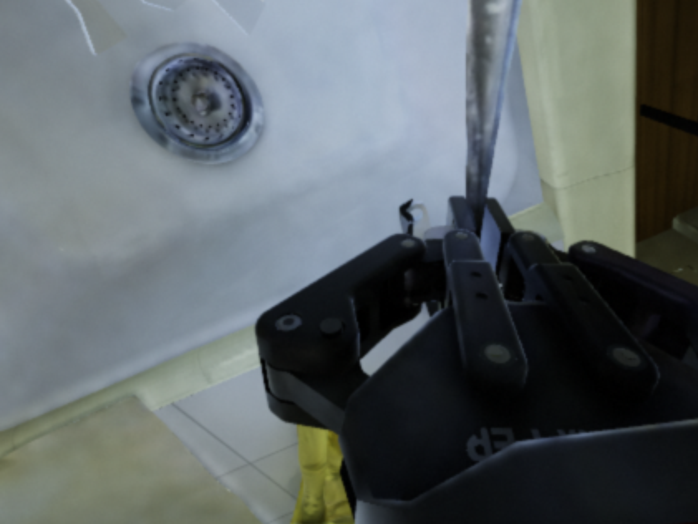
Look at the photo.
Query: For this image, determine the depth of the sink drain strainer at [209, 87].
Result: Somewhere near 373 millimeters.
Query: Would the beige sheet at [131, 481] be more than 690 millimeters from the camera in this shot?
Result: no
Query: How much distance lies between the silver fork at [499, 4] and the beige sheet at [131, 481], point to point?
Result: ~439 millimeters
Query: Check whether the distance from the camera to the silver fork at [499, 4] is below 180 millimeters.
Result: yes
Query: How far back from the lens is the spot at pixel [106, 198]?
Result: It's roughly 412 millimeters from the lens.
